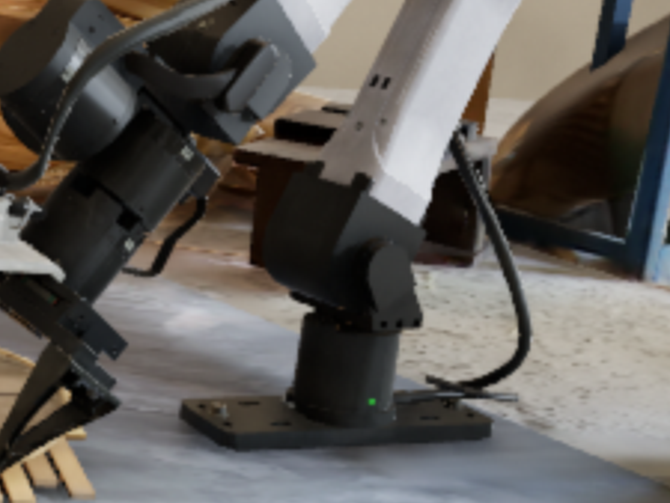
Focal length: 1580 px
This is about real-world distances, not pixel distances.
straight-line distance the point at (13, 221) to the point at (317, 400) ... 257 millimetres
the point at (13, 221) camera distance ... 811 millimetres
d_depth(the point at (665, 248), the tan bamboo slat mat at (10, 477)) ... 875 millimetres
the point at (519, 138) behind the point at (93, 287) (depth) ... 1095 millimetres
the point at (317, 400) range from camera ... 985 millimetres
